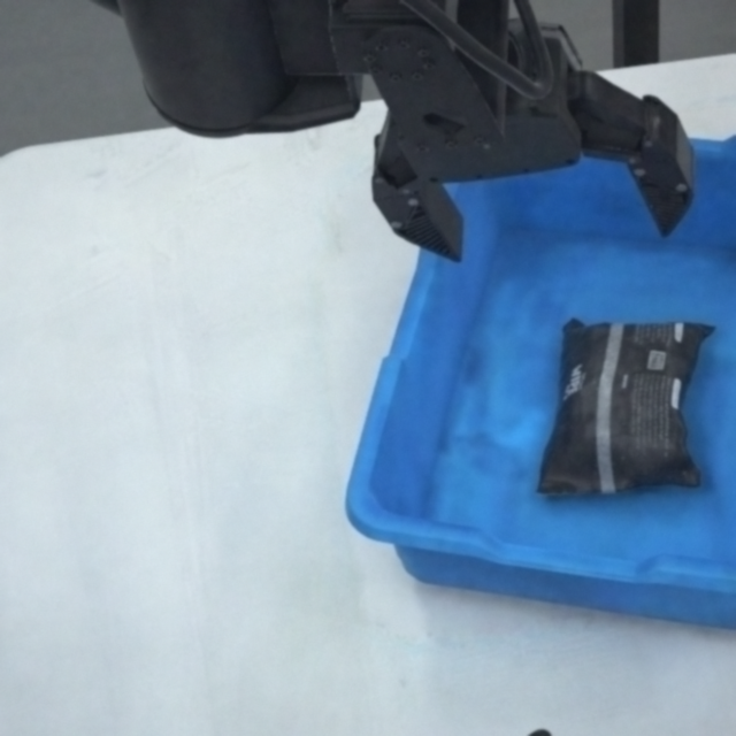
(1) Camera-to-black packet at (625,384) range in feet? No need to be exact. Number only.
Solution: 4
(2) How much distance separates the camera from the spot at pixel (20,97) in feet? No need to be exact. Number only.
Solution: 9
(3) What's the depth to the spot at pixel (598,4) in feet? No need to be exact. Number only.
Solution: 9
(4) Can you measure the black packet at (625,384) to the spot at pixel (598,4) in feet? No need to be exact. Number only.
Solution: 5
